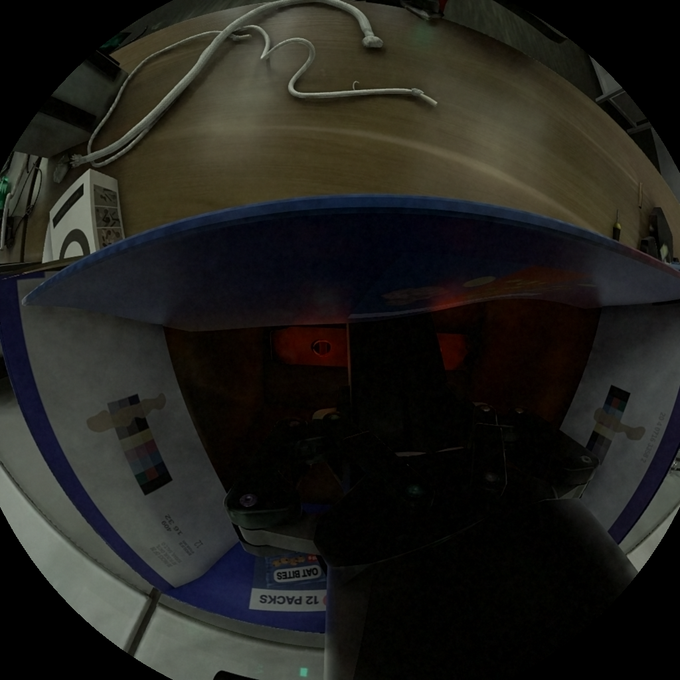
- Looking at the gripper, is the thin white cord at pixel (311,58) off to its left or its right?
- It's left for the thin white cord at pixel (311,58).
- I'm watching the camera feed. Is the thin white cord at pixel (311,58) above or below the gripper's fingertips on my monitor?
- In the picture, the thin white cord at pixel (311,58) is above the gripper's fingertips.
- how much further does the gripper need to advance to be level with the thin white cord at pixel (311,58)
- Roughly 7.7 cm ahead of the tips.
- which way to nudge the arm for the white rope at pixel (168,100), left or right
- It's left for the white rope at pixel (168,100).
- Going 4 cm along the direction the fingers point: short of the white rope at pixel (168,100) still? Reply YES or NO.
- YES
